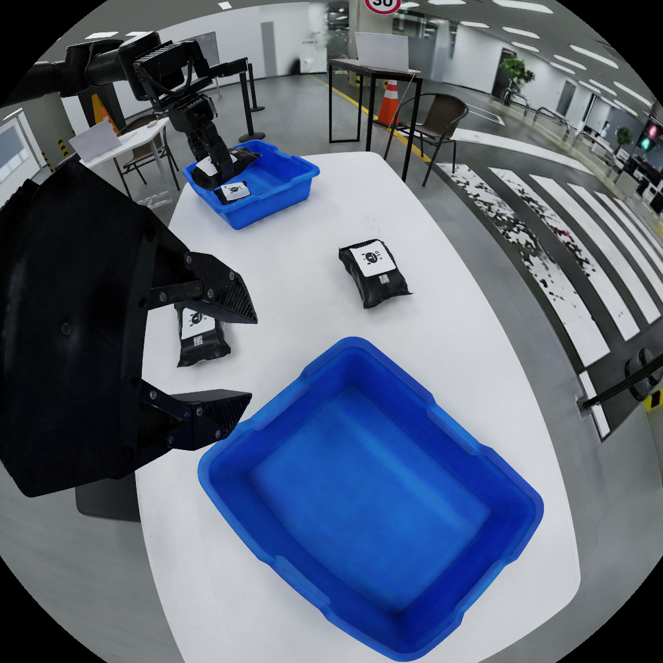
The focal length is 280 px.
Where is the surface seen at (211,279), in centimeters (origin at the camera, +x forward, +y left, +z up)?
(12.8, 6.0, 2.6)

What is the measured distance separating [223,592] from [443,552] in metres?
0.28

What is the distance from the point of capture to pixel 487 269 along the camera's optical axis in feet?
4.94

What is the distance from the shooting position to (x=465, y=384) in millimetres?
356

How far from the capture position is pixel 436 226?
534 millimetres

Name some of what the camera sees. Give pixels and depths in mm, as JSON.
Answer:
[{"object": "blue bin", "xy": [383, 518], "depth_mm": 268}, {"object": "laptop", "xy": [370, 48], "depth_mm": 1003}, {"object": "high desk", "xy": [371, 73], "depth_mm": 1077}, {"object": "black packet", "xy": [209, 177], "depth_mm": 404}, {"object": "white table", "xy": [137, 138], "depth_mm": 1127}]

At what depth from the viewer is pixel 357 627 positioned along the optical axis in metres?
0.15

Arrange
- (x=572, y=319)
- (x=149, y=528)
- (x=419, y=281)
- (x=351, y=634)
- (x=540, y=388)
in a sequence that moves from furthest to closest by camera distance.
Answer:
(x=572, y=319) > (x=540, y=388) > (x=419, y=281) > (x=149, y=528) > (x=351, y=634)

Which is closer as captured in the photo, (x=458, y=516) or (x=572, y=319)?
(x=458, y=516)

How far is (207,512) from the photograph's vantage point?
0.27m

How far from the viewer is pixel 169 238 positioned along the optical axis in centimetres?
10.0

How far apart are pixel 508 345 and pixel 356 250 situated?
0.970 ft

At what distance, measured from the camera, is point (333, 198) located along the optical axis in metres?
0.58

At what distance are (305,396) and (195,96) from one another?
0.47m

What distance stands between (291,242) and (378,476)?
0.42 m

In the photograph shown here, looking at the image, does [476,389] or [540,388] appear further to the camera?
[540,388]

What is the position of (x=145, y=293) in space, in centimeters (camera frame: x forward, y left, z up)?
(7.0, 5.6, 1.2)

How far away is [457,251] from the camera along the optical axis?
5.162 feet
